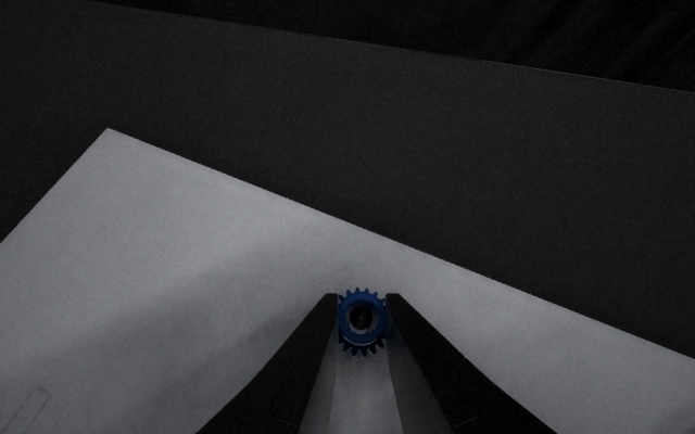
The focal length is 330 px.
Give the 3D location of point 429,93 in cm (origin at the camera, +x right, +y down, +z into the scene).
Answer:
(4.7, -7.0, 18.6)

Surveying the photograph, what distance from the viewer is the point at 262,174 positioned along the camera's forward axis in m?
0.163

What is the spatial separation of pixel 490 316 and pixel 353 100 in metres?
0.129

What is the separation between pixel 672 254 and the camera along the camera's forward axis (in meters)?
0.146

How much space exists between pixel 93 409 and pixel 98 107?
0.153 metres

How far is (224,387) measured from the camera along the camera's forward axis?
11.7cm

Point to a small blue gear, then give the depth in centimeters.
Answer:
(366, 345), 10.6 centimeters

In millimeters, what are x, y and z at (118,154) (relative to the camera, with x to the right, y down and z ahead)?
(-111, -30, 159)

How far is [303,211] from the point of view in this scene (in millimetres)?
146

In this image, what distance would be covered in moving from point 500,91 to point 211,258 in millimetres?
176

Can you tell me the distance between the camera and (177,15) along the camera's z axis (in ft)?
0.703

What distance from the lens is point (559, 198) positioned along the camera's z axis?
15.8 cm

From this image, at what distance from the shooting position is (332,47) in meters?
0.202

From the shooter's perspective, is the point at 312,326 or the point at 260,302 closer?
the point at 312,326

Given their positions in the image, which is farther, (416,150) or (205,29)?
(205,29)

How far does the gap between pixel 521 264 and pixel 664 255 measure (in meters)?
0.064

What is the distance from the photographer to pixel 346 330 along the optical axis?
3.86 inches

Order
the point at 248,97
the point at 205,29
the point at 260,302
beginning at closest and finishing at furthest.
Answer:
the point at 260,302
the point at 248,97
the point at 205,29
